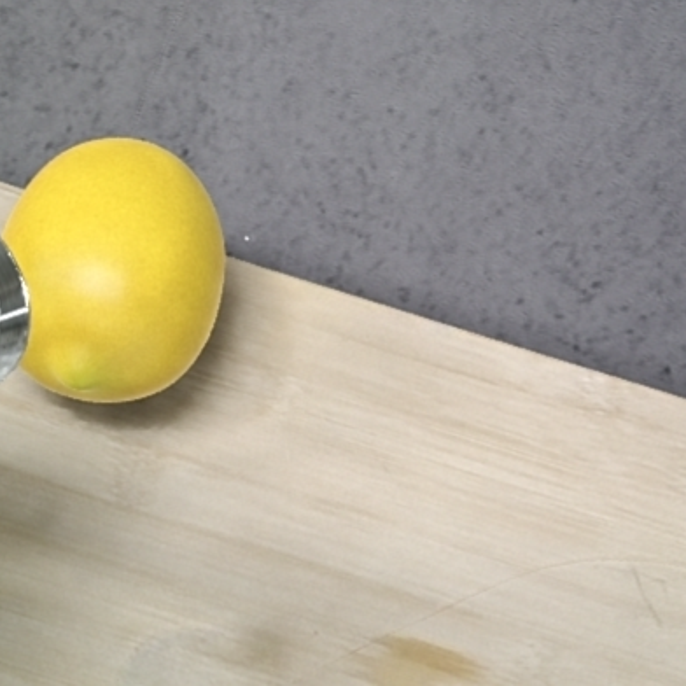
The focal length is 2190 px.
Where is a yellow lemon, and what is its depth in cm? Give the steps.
Location: (95, 261)
Edge pixels: (99, 140), (134, 398)
Size in the image = √((134 − 99)² + (398 − 140)²) = 260 px
Real size ≈ 7.6 cm
Depth = focal length × real size / size in the image = 2190 × 7.6 / 260 = 64.0 cm
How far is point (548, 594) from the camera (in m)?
0.62
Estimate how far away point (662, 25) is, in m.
0.82
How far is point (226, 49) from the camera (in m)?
0.77
